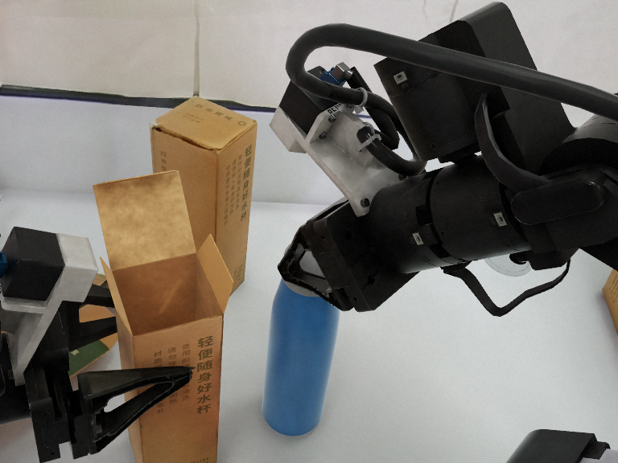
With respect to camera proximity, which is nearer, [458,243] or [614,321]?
[458,243]

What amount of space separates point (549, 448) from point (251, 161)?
0.349 meters

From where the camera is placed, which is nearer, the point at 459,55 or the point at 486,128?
the point at 459,55

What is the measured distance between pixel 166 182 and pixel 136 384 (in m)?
0.138

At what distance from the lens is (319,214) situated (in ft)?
1.474

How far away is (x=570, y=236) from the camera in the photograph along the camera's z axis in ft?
1.040

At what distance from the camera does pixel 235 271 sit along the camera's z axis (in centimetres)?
73.6

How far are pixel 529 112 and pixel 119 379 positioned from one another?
0.285 meters

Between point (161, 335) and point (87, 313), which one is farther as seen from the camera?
point (87, 313)

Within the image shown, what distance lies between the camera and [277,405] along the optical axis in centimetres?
60.8

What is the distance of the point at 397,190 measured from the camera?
42.4 cm

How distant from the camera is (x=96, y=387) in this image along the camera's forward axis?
42.8 cm

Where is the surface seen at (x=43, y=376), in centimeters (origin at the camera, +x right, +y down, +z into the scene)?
(-16.0, 8.8, 43.2)

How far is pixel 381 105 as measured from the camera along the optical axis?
1.431 ft

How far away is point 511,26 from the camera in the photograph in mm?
354

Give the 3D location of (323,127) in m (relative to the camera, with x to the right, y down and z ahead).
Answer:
(0.009, -0.064, 0.440)

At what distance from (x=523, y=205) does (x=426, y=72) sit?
0.276 feet
